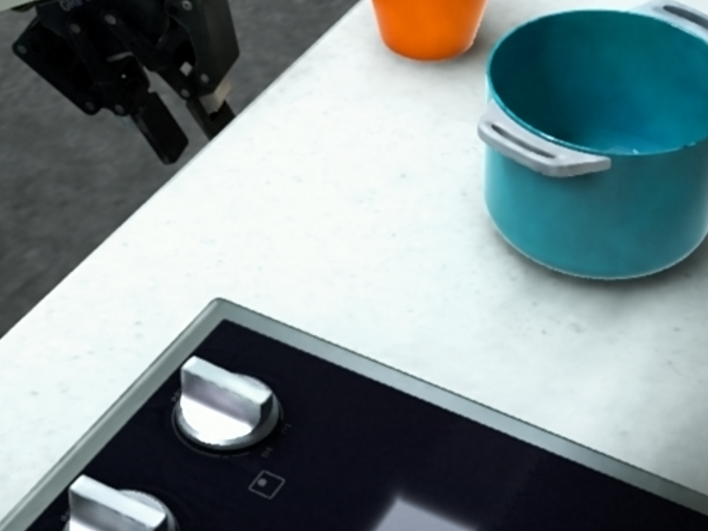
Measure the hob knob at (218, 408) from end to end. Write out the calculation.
True size ~ 4.0 cm
Opposite edges: (181, 395), (273, 427)
Size in pixels = sqrt((273 - 181)**2 + (427 - 395)**2) = 97 px
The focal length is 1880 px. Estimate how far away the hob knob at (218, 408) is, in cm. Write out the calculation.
Depth = focal length * true size / size in pixels = 1880 * 4.0 / 97 = 77.5 cm
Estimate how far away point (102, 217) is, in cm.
225.3
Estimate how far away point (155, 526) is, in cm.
69.5
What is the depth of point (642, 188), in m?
0.811
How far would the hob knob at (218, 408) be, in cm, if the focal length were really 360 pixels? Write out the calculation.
Depth = focal length * true size / size in pixels = 360 * 4.0 / 97 = 14.8 cm
